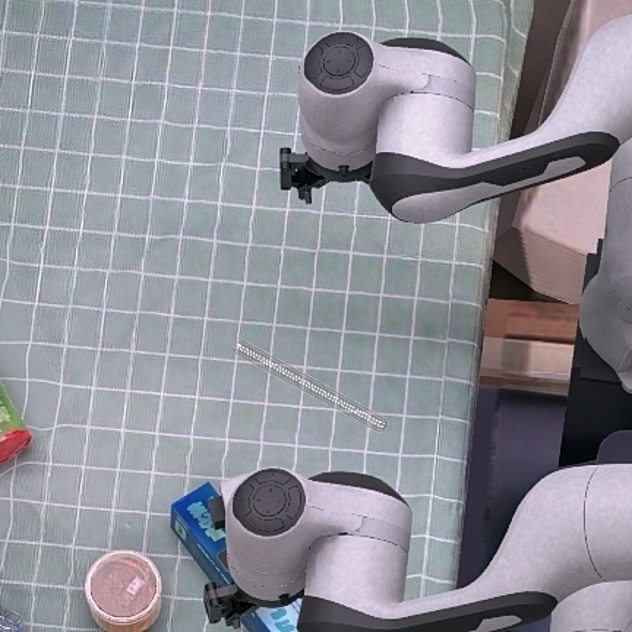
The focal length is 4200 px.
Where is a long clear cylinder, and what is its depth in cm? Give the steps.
Position in the image: (250, 356)
Edge pixels: (234, 343), (387, 428)
Span in pixels = sqrt((387 - 234)^2 + (428 - 343)^2) = 175 px
Real span ≈ 19.8 cm
Depth = focal length * real span / span in pixels = 4200 * 19.8 / 175 = 475.2 cm
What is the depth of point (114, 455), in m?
4.67
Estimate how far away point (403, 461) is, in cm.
466.5
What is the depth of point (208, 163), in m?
4.80
